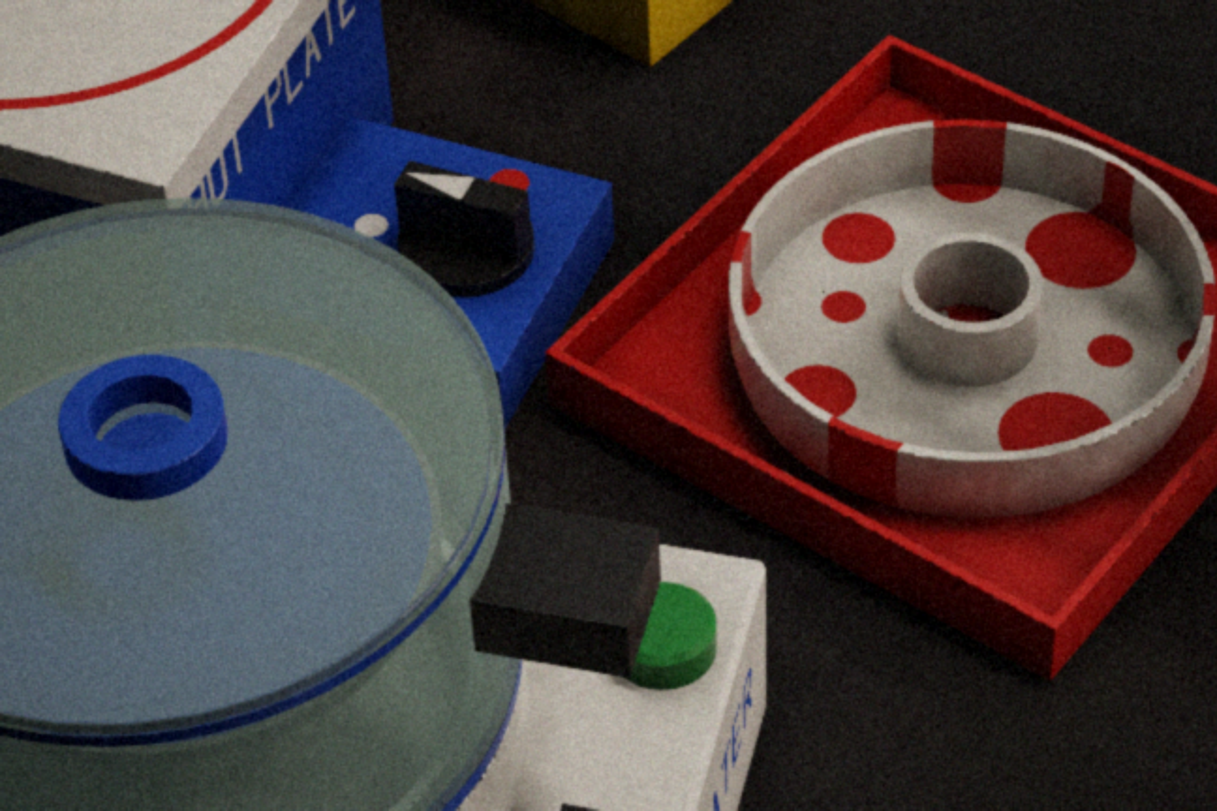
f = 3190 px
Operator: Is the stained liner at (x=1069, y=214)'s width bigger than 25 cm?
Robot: No.
